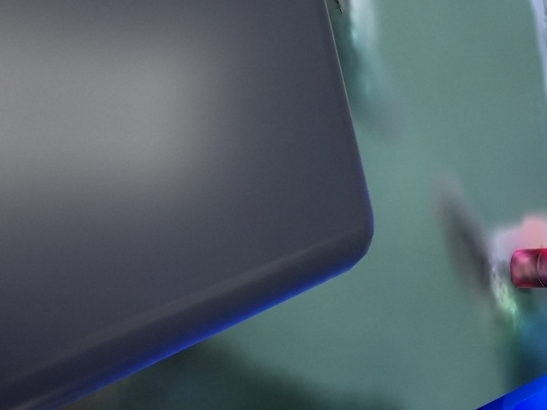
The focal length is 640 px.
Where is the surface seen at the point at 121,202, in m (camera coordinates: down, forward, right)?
(0.000, 0.099, -0.023)

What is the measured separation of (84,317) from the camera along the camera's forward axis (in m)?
0.094

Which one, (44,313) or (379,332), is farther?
(379,332)

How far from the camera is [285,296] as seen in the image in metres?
0.128

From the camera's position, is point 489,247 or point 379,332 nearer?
point 379,332

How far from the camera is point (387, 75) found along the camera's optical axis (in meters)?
0.467

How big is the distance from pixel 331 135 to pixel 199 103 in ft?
0.109

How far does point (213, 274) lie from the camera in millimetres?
110

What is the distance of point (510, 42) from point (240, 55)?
1.797 ft

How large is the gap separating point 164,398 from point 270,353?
72 mm

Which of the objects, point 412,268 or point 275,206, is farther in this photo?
point 412,268

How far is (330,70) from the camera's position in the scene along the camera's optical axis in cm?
13.5

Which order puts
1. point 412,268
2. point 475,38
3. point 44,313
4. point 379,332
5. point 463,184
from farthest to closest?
1. point 475,38
2. point 463,184
3. point 412,268
4. point 379,332
5. point 44,313

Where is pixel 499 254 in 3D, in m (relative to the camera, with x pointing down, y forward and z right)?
(0.042, 0.551, 0.193)

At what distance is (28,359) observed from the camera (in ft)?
0.288

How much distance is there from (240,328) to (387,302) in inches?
5.14

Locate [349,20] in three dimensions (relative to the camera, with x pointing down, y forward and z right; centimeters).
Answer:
(-12.7, 44.4, 5.2)

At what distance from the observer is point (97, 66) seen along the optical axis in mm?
99

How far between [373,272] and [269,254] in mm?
326

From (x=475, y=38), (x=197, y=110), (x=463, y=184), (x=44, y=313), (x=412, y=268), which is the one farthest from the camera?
(x=475, y=38)

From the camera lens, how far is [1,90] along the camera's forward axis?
8.9 centimetres

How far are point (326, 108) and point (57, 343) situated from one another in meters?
0.071

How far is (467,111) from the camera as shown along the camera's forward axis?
1.765 ft
